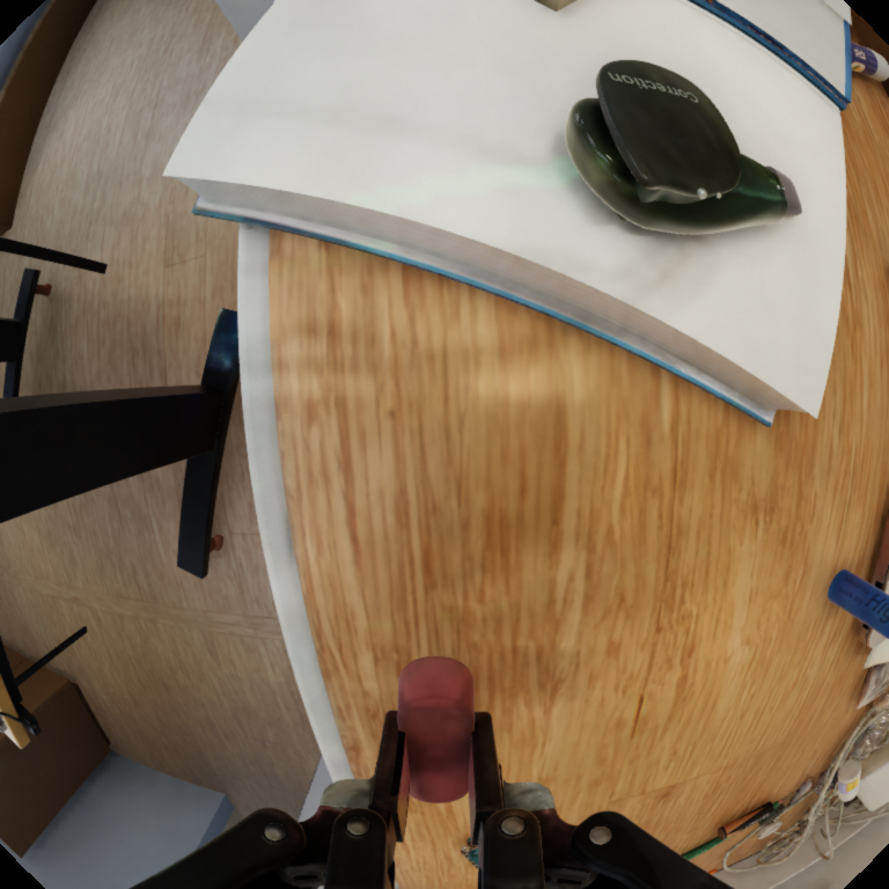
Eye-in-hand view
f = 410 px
Prompt: displacement to the blue marker at column 859, row 594, fingertip origin, gripper axes
A rough figure will do. Reply in plain English.
Response: 20 cm right, 2 cm up and 1 cm forward in the gripper frame.

